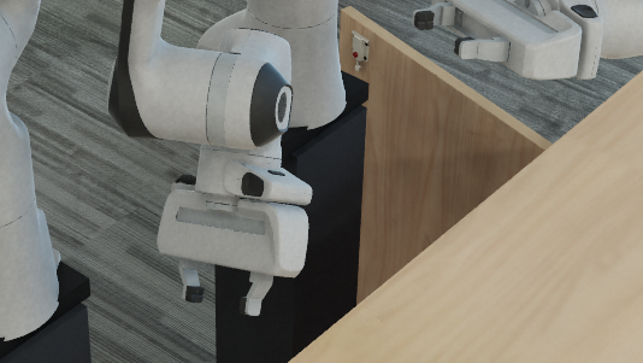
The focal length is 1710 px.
Operator: Guess how far pixel 311,64 is from the lens. Use feet. Just the number.
Robot: 6.8
Operator: Guess how far pixel 636,241 is from the lens. Use feet. Just the number.
Robot: 6.5
Operator: Guess how far pixel 166,128 is from the lens. Use feet. Just the number.
Robot: 5.7
Operator: Guess how far pixel 190,150 is from the lens. Use feet. Just the number.
Robot: 11.8
